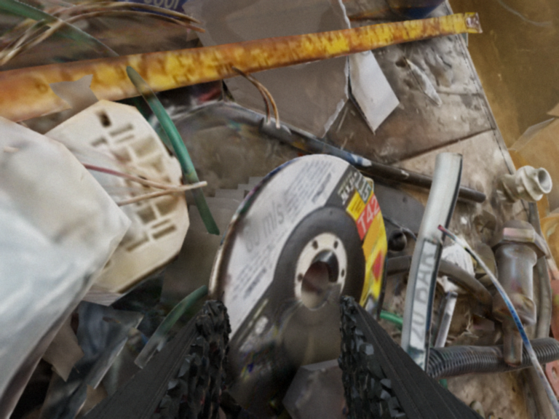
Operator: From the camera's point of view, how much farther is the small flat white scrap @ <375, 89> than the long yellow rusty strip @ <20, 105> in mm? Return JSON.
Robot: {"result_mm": 138}
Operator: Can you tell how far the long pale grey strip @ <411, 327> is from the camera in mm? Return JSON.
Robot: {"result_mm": 174}
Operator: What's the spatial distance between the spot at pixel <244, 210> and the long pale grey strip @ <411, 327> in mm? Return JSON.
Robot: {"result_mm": 105}
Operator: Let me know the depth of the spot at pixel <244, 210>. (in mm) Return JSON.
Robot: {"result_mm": 126}
